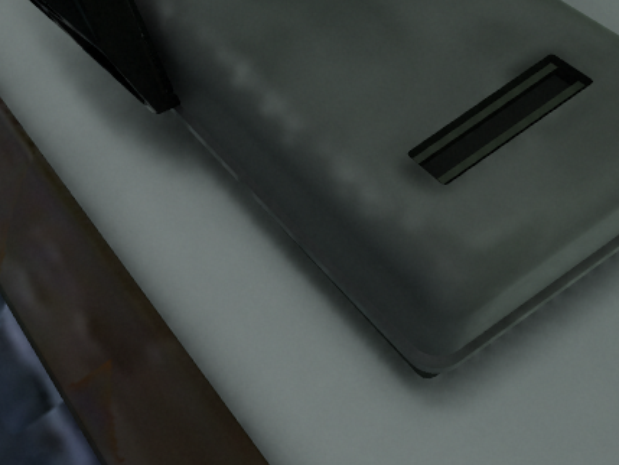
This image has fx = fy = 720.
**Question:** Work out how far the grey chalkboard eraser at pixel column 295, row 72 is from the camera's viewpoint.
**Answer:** 4.6 inches

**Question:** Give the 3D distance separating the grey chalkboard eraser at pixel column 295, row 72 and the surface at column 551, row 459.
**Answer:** 2.9 inches

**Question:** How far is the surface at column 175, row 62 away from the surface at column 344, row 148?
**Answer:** 1.5 inches

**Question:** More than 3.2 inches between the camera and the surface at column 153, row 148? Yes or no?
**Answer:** yes

